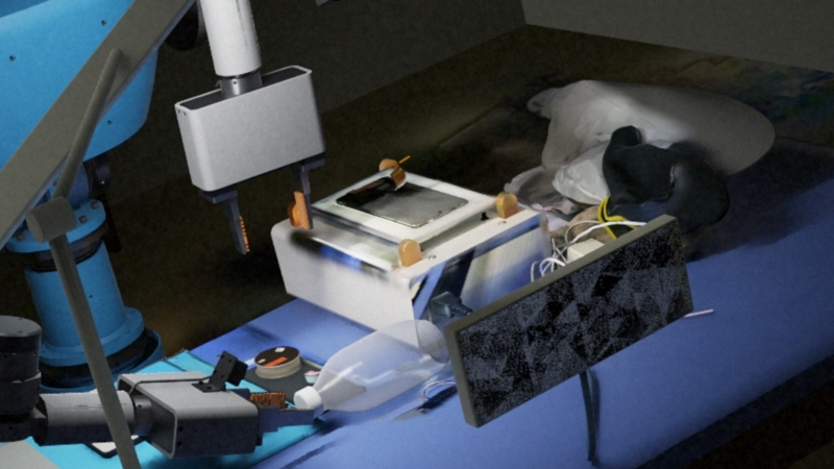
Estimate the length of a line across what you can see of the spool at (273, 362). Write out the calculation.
Actual size ≈ 4.5 cm
Opposite edges: (256, 366), (299, 358)
Size in pixels = √((299 - 256)² + (366 - 358)²) = 44 px
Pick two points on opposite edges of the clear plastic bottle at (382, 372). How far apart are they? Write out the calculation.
Actual size ≈ 6.8 cm
Opposite edges: (364, 336), (395, 396)
Size in pixels = √((395 - 364)² + (396 - 336)²) = 68 px
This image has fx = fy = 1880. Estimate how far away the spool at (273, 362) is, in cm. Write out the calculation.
Distance = focal length × actual size / size in pixels = 1880 × 4.5 / 44 = 192.3 cm
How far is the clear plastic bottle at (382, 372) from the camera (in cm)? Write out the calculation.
Distance = focal length × actual size / size in pixels = 1880 × 6.8 / 68 = 188.0 cm
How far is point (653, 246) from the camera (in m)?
1.580
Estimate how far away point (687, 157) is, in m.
2.005
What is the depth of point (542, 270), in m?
1.938
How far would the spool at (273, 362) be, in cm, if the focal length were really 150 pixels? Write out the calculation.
Distance = focal length × actual size / size in pixels = 150 × 4.5 / 44 = 15.3 cm
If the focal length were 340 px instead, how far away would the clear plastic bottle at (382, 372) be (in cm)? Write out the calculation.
Distance = focal length × actual size / size in pixels = 340 × 6.8 / 68 = 34.0 cm
